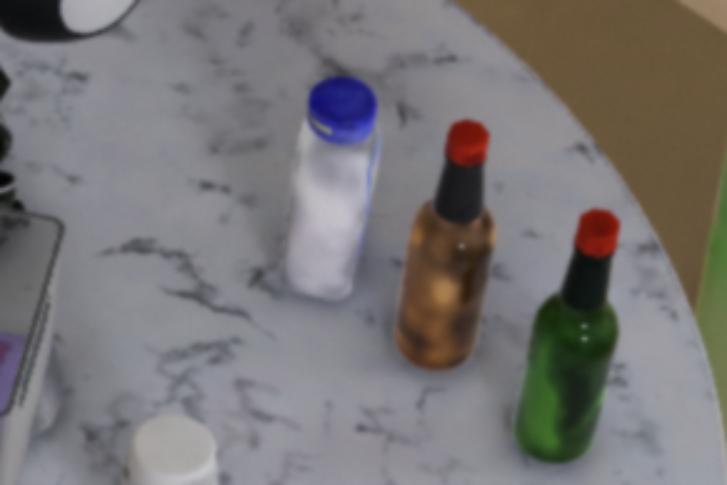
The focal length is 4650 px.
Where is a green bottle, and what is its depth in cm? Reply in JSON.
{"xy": [573, 413], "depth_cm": 264.4}
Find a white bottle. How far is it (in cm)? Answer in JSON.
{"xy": [321, 216], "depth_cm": 269.0}
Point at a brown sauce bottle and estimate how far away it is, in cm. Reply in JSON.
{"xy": [470, 231], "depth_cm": 264.1}
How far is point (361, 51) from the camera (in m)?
2.89
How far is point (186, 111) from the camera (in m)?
2.85
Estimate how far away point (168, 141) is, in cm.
283.1
